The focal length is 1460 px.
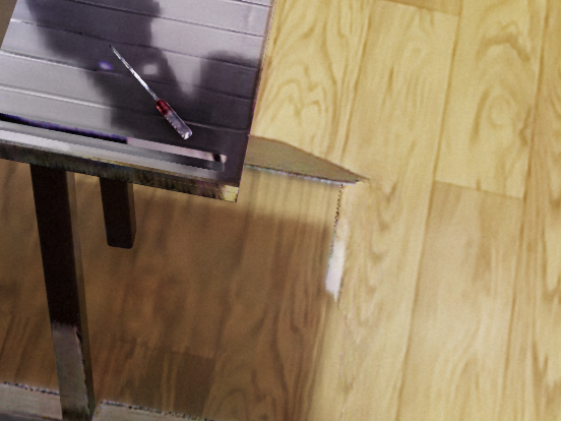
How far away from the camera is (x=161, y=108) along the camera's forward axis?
121.1 centimetres

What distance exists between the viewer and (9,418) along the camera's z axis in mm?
1469

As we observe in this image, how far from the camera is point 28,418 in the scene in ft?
4.855

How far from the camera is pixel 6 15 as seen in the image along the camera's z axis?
0.739m

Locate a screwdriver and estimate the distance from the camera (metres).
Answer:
(167, 113), 1.208 metres

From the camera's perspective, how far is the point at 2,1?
0.723 m
